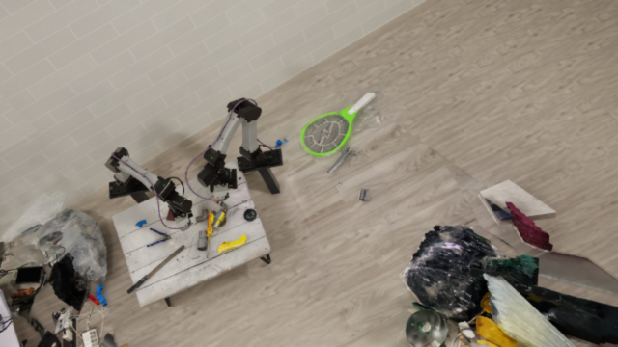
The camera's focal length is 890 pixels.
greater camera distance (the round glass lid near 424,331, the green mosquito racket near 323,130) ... the green mosquito racket
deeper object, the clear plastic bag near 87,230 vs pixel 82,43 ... the clear plastic bag near 87,230
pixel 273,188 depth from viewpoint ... 425 cm
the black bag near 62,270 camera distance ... 418 cm
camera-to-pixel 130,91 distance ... 405 cm
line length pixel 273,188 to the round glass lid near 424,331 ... 105 cm
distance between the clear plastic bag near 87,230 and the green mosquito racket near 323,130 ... 124 cm
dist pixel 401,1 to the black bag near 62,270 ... 214 cm
